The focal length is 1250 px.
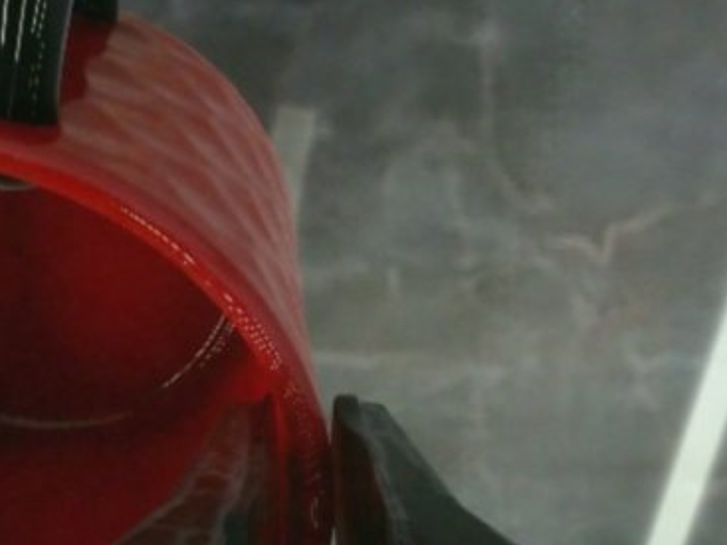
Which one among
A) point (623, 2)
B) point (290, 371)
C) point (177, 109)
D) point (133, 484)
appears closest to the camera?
point (290, 371)

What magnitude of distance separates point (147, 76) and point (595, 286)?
142 millimetres

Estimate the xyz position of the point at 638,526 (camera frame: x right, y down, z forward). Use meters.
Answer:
(0.065, 0.060, 0.300)

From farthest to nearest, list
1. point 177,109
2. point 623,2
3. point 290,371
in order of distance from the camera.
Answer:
point 623,2
point 177,109
point 290,371

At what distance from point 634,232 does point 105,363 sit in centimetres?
12.2

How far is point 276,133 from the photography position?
26.3 cm

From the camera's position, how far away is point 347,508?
0.13 m

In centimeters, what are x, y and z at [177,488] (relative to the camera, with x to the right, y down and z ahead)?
(-1.7, 2.0, 11.2)

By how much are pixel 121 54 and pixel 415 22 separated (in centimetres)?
10.3

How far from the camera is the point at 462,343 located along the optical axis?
0.924 ft

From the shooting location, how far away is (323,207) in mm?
269

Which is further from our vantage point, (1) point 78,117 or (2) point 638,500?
(2) point 638,500

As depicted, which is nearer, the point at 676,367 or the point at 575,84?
the point at 575,84

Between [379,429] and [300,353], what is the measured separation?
0.040 ft

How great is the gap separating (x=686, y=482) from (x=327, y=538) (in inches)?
7.01

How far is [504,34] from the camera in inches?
10.18

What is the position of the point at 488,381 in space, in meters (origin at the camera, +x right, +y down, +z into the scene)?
(0.028, 0.025, 0.285)

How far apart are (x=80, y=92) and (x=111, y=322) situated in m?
0.08

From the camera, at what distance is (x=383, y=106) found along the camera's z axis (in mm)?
262

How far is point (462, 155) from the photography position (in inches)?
10.50

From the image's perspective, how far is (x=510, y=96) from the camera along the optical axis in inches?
10.36

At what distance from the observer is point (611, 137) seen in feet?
0.88

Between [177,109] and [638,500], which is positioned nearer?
[177,109]
